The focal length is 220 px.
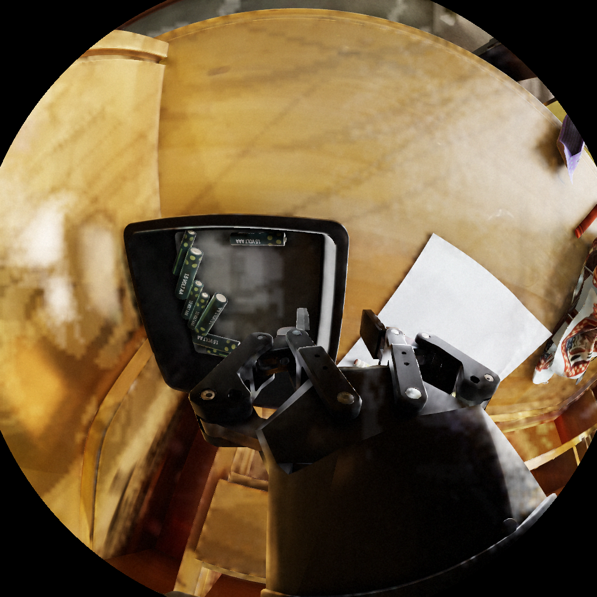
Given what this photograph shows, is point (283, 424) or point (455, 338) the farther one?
point (455, 338)

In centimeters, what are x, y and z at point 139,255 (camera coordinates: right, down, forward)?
(-12.8, -3.5, 14.8)

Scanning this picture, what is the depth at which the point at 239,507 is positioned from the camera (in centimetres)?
11.9

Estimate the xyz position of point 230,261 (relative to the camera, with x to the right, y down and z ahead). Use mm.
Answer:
(-58, -32, 185)

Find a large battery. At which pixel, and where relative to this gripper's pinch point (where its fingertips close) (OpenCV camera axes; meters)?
(223, 347), offset (-0.101, 0.031, 0.041)

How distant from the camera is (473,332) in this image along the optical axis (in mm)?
198

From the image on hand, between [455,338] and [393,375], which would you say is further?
[455,338]

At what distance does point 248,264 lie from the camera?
0.18 metres

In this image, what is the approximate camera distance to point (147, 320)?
16.6 cm

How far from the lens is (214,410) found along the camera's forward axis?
0.221 feet

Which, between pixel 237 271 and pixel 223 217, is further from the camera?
pixel 237 271

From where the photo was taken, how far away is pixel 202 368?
0.22 meters

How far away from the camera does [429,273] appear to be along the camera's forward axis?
171 millimetres

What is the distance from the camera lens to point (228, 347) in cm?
21.0

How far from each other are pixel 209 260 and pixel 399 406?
180 mm

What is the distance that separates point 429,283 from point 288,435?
0.576 ft

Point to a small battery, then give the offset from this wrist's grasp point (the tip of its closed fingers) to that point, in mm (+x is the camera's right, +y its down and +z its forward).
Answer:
(195, 317), offset (-127, 2, 33)

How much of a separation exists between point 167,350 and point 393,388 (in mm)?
205

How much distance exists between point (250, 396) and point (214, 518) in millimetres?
149
